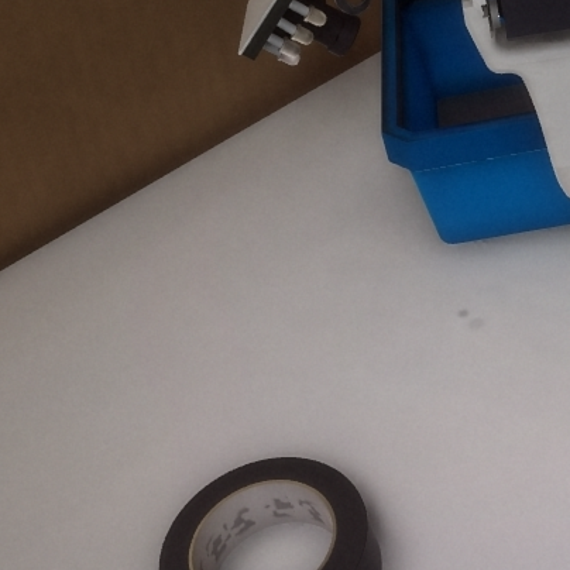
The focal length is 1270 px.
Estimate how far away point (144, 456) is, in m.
0.407
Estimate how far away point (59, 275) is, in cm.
48.8
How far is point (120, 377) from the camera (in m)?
0.437
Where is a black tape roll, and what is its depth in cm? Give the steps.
Location: (254, 498)
Endpoints: (160, 550), (380, 550)
Span in the image = 380 - 160 = 220 px
Physical span ~ 6.1 cm
Depth = focal length * physical span / span in the image = 1270 * 6.1 / 220 = 35.2 cm
